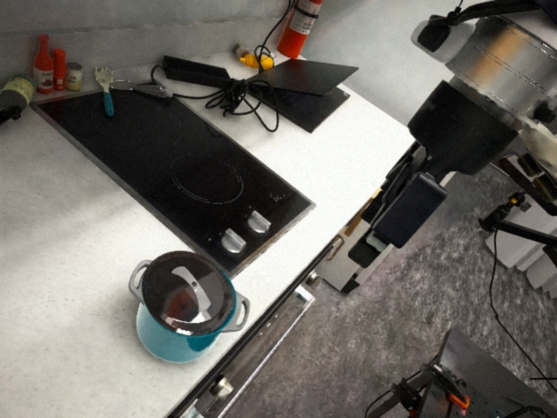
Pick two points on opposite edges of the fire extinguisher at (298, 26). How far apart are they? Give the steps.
Actual size ≈ 8.3 cm
Edge pixels: (286, 22), (309, 30)
Size in pixels = √((309 - 286)² + (30 - 22)²) = 24 px
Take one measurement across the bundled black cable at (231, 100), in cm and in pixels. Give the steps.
Actual size ≈ 8.3 cm
Edge pixels: (222, 114), (243, 85)
Size in pixels = √((243 - 222)² + (114 - 85)²) = 36 px
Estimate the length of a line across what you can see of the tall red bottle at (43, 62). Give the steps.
Actual size ≈ 10.9 cm
Edge pixels: (43, 34), (43, 93)
Size in pixels = 93 - 34 = 59 px
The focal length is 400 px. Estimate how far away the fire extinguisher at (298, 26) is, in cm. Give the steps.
Depth = focal length · actual size / size in pixels = 400 · 8.3 / 24 = 138.3 cm
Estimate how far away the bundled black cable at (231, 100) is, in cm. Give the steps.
Depth = focal length · actual size / size in pixels = 400 · 8.3 / 36 = 92.2 cm
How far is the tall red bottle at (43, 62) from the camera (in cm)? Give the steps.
Depth = focal length · actual size / size in pixels = 400 · 10.9 / 59 = 73.9 cm
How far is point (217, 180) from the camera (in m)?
0.773
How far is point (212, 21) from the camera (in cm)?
108.6
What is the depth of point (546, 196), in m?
0.301
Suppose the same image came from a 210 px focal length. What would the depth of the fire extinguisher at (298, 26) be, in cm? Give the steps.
Depth = focal length · actual size / size in pixels = 210 · 8.3 / 24 = 72.6 cm
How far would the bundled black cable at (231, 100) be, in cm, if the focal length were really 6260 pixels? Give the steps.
Depth = focal length · actual size / size in pixels = 6260 · 8.3 / 36 = 1443.3 cm
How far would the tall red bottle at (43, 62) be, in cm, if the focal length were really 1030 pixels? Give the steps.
Depth = focal length · actual size / size in pixels = 1030 · 10.9 / 59 = 190.3 cm
